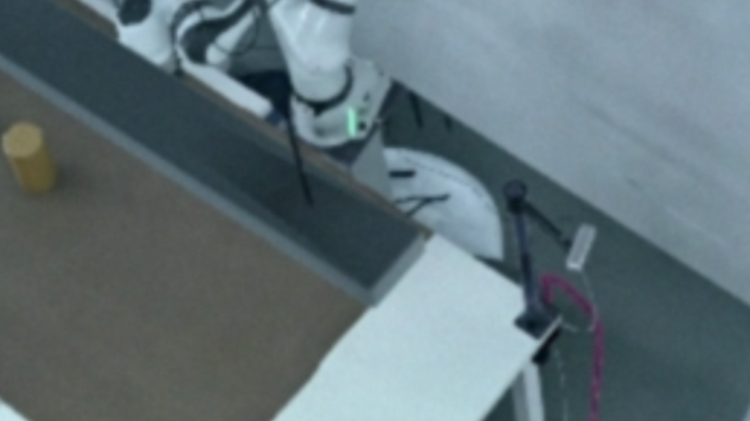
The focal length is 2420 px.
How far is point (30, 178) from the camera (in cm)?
489.8
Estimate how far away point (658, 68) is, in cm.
493.5
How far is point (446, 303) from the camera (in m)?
4.714
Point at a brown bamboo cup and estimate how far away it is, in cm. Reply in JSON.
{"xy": [27, 169], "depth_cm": 486.9}
